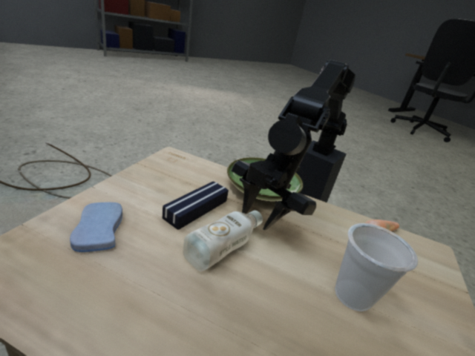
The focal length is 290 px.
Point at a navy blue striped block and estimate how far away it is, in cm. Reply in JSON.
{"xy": [182, 213], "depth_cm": 57.7}
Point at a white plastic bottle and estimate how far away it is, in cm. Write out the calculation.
Location: (220, 233)
Edges: (210, 223), (229, 252)
Apparent size = √((229 − 210)² + (252 − 223)²) = 35 px
Physical size ≈ 6.6 cm
Distance = focal length × physical size ÷ apparent size = 290 × 6.6 ÷ 35 = 54.7 cm
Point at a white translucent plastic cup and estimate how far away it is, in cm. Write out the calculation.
Location: (387, 257)
Edges: (334, 290), (397, 235)
Apparent size = √((397 − 334)² + (290 − 235)²) = 84 px
Physical size ≈ 14.1 cm
Distance = focal length × physical size ÷ apparent size = 290 × 14.1 ÷ 84 = 48.7 cm
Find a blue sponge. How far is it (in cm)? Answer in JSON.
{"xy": [96, 237], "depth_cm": 50.4}
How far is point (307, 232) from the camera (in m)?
0.647
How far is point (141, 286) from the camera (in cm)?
45.7
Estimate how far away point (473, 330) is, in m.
0.494
